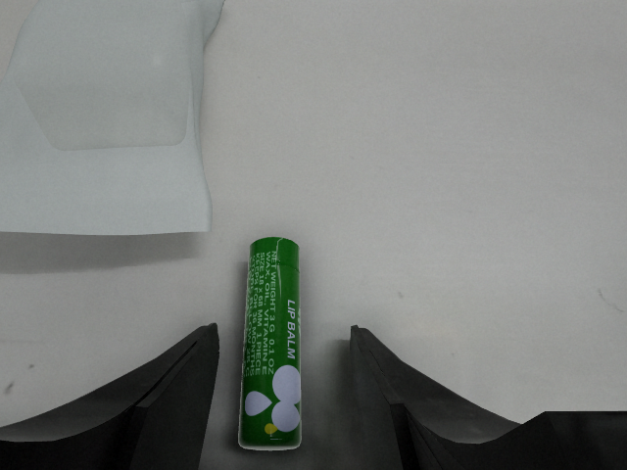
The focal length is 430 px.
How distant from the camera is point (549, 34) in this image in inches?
9.72

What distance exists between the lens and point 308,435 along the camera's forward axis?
0.463 ft

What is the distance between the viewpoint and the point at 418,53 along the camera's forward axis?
0.239m

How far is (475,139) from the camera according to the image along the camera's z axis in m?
0.207

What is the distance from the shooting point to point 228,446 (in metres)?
0.139

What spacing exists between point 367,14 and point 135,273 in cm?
20.0

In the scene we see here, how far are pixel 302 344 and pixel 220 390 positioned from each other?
33mm

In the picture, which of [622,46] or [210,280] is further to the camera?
[622,46]

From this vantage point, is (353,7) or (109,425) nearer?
(109,425)

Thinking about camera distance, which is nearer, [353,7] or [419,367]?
[419,367]

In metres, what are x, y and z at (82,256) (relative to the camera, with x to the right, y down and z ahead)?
(-0.096, 0.009, 0.174)

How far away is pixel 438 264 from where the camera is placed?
173mm

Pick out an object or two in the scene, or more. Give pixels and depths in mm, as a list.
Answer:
- green tube (267, 251): 152 mm

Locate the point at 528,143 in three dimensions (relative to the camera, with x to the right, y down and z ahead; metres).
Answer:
(0.100, -0.043, 0.206)

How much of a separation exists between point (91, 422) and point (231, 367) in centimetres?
8.2

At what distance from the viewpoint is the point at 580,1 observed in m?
0.263

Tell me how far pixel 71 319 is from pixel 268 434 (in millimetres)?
91

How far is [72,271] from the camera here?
170 mm
